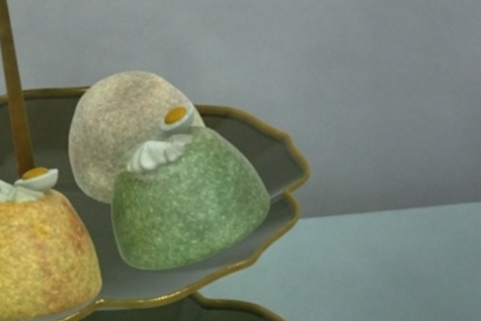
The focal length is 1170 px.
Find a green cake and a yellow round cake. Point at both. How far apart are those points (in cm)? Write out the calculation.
Green cake: at (186, 217), depth ≈ 38.7 cm
Yellow round cake: at (28, 267), depth ≈ 36.0 cm
Gap across the image ≈ 5.2 cm
Depth gap = 38.7 - 36.0 = 2.7 cm
Distance = √(gap across the image² + depth gap²) = √(5.2² + 2.7²) = 5.9 cm
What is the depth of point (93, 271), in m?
0.38
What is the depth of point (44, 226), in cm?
36.6
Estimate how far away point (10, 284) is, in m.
0.36
